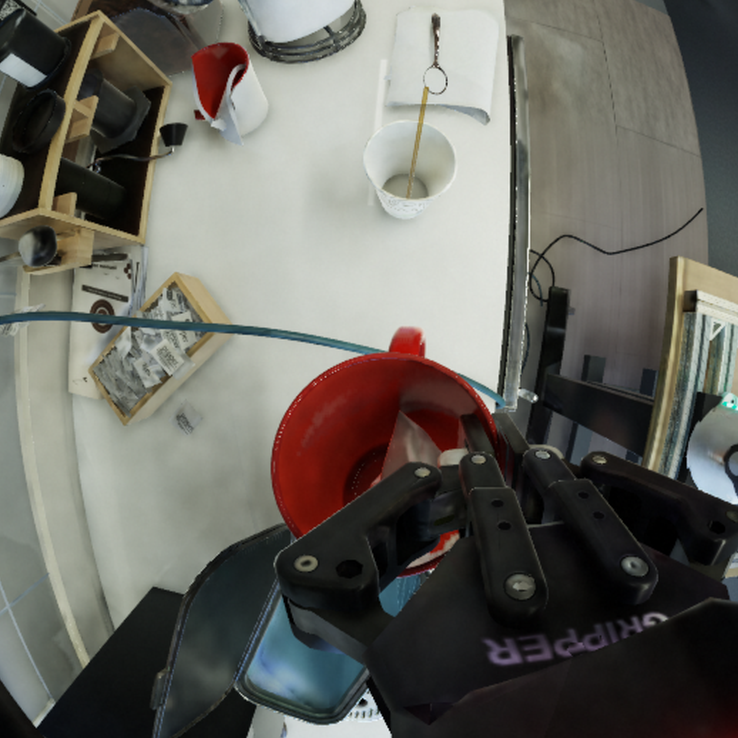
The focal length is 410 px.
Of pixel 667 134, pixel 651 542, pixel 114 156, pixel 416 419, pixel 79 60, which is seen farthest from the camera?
pixel 667 134

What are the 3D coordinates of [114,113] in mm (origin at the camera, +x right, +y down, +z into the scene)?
(-328, -339, 390)

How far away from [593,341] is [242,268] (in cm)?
126.2

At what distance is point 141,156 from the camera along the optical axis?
1.503 feet

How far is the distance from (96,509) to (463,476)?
0.640 m

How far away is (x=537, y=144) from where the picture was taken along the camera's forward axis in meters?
1.253

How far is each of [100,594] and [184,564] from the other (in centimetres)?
21.3

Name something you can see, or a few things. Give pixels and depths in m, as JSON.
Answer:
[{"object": "black canister", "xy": [49, 77], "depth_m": 0.267}, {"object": "white paper towel sheet", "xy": [473, 71], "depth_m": 0.429}]

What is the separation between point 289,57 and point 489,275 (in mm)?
409

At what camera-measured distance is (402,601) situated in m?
0.318

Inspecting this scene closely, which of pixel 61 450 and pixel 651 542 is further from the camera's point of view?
pixel 61 450

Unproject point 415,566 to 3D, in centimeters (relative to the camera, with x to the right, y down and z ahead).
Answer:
(1.6, 6.9, 13.2)

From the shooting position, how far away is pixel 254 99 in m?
0.403

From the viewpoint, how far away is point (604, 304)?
1.294 m

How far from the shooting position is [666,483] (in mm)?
95

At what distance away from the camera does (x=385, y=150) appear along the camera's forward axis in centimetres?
38.7

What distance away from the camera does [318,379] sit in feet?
0.551
